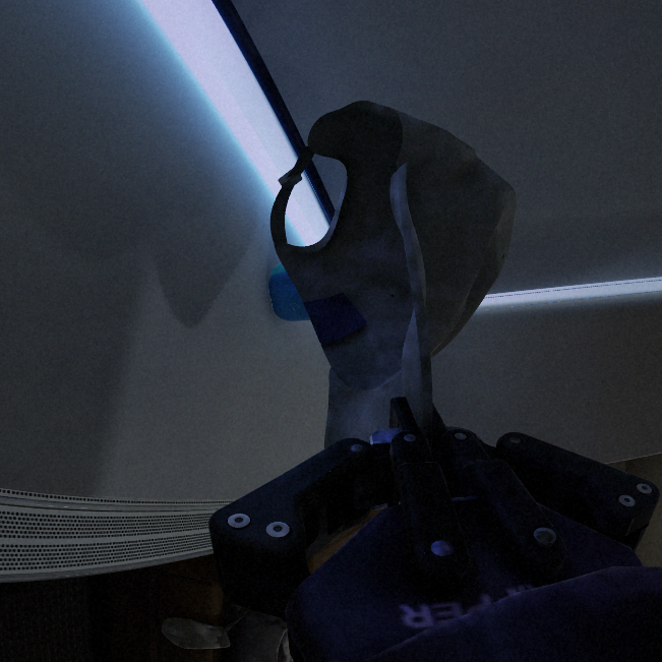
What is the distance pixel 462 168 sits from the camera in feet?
0.65

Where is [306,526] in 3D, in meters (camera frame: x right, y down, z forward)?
(-0.007, 0.057, 0.105)

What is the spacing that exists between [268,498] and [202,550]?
1.797 feet

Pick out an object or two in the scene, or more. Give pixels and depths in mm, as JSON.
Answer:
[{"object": "grey cap", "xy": [406, 279], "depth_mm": 338}]

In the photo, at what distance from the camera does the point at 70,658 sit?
0.66 meters

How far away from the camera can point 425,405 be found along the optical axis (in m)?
0.12

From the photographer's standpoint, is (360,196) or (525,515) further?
(360,196)

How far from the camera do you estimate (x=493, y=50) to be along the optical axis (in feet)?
1.04

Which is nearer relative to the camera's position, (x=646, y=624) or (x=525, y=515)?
(x=646, y=624)

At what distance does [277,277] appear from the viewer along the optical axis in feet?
1.42

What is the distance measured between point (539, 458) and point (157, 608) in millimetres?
1087

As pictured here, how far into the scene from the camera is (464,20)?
11.31 inches

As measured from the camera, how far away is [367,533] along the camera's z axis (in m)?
0.08

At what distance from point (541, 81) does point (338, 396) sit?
0.42 metres

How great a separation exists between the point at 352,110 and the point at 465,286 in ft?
0.46

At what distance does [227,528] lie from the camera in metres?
0.08

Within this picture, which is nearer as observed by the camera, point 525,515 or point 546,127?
point 525,515

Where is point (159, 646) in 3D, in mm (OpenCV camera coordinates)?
(-442, 833, 723)
